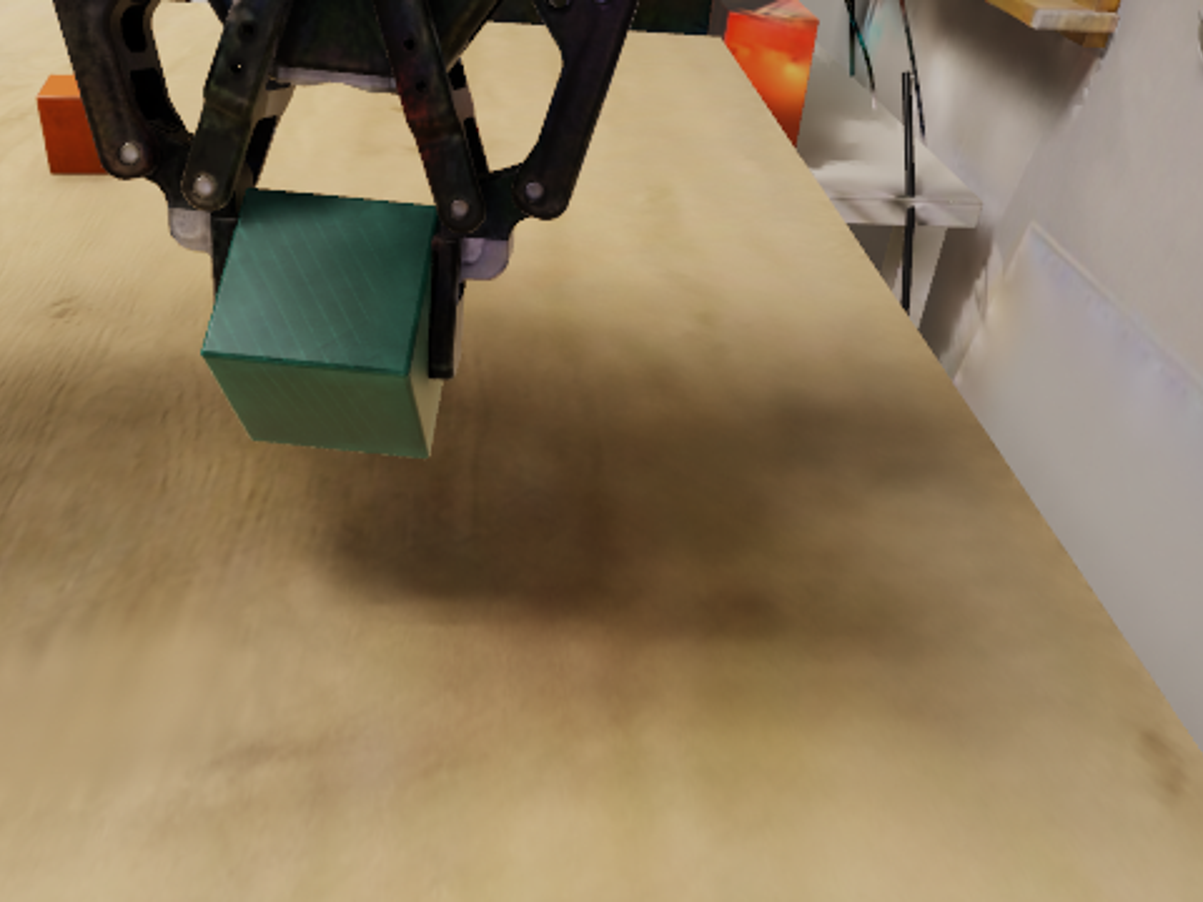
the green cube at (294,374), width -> 52 millimetres.
